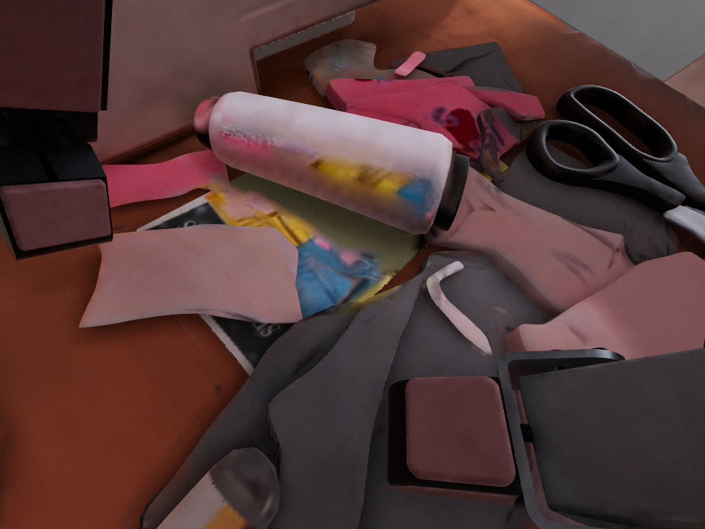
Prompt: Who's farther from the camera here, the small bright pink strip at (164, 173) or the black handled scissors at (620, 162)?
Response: the black handled scissors

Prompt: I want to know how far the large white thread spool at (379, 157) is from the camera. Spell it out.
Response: thirteen centimetres

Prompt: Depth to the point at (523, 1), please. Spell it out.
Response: thirty centimetres

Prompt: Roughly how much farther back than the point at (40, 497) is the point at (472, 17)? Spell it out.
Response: nineteen centimetres

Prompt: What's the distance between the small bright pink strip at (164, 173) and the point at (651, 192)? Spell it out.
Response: twenty-four centimetres

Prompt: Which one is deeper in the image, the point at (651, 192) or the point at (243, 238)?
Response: the point at (651, 192)

